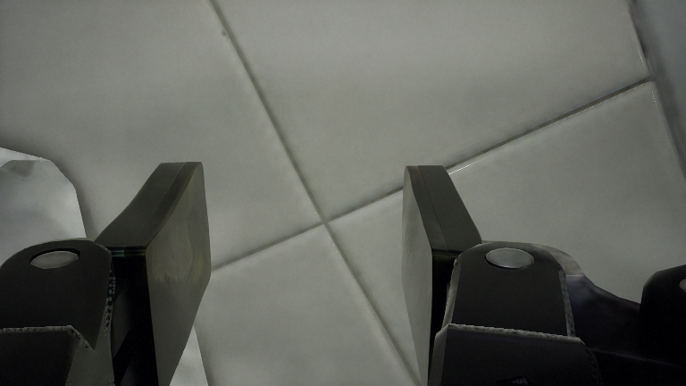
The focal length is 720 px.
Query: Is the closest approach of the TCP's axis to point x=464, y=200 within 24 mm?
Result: nope
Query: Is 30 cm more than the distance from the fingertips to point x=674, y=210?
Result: yep
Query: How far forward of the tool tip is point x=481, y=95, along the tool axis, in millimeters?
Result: around 102 mm
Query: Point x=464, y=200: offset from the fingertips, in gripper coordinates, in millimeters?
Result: 46 mm to the right, 35 mm down, 102 mm forward
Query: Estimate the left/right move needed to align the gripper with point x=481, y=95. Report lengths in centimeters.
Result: 4.9 cm to the right
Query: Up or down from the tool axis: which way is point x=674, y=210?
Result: down
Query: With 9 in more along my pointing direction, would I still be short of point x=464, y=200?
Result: nope
